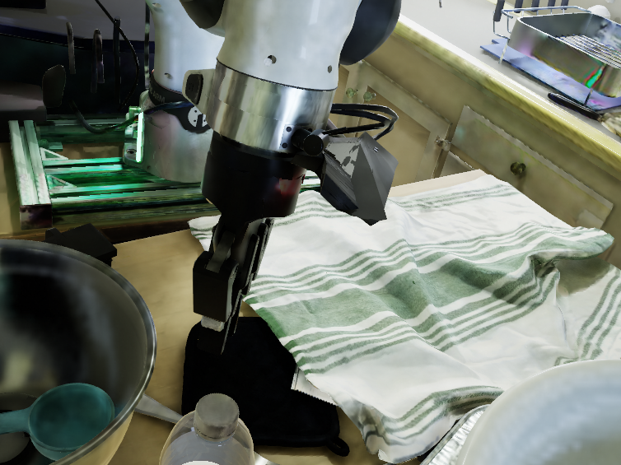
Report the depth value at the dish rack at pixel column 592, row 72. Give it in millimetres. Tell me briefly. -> From the lens, the dish rack at pixel column 592, row 72 is about 1496 mm away.
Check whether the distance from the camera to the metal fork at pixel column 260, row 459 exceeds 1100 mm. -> No
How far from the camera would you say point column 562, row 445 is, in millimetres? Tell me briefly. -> Measured from the camera, point column 562, row 445 is 355 mm away.
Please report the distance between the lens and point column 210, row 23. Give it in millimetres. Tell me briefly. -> From the viewpoint of this photo, point column 210, row 23 is 493 mm away.
